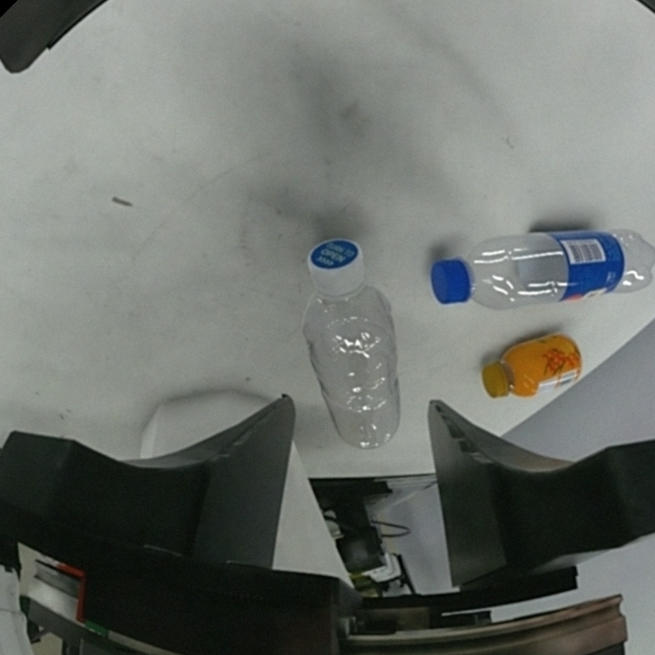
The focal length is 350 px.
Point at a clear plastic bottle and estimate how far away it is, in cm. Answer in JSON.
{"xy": [367, 341], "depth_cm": 20.7}
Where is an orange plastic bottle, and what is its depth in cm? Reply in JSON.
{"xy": [544, 362], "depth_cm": 35.4}
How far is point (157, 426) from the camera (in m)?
0.269
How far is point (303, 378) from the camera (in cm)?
32.1
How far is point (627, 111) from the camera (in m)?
0.163
